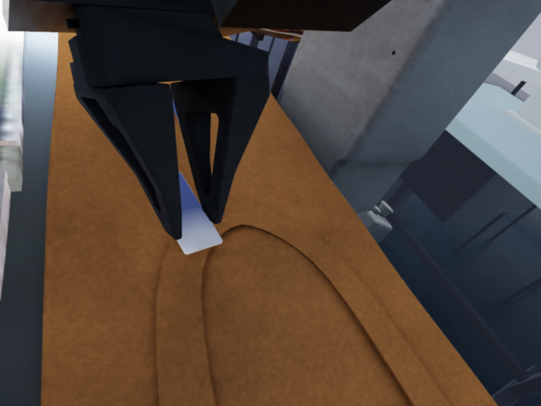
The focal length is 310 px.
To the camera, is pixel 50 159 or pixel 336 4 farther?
pixel 50 159

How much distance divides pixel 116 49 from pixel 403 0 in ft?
1.006

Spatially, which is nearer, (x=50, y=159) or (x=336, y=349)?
(x=336, y=349)

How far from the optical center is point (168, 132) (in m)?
0.115

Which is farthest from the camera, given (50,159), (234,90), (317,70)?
(317,70)

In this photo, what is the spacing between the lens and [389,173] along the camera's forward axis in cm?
46.9

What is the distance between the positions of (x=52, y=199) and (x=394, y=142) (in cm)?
36.1

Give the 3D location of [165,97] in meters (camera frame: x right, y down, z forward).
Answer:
(-0.036, -0.036, 0.107)

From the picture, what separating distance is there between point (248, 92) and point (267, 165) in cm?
16.7

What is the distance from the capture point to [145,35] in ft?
0.333

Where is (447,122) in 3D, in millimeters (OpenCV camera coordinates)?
(235, -107, 414)

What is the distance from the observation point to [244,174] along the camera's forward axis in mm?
275

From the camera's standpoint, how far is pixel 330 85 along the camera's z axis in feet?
1.288

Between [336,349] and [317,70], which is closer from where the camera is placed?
[336,349]

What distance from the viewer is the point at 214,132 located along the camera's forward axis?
11.94 inches

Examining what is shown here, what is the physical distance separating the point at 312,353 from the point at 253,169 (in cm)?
16.2

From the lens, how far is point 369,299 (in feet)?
0.719

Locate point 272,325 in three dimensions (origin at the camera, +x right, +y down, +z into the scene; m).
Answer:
(0.001, 0.072, 0.183)

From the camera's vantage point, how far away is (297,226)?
24.7cm

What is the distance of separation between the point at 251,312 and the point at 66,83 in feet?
0.864

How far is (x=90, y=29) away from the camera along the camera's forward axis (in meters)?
0.091

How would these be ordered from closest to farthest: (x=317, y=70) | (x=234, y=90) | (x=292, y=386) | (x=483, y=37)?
(x=234, y=90), (x=292, y=386), (x=483, y=37), (x=317, y=70)

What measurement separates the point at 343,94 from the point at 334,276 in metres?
0.242
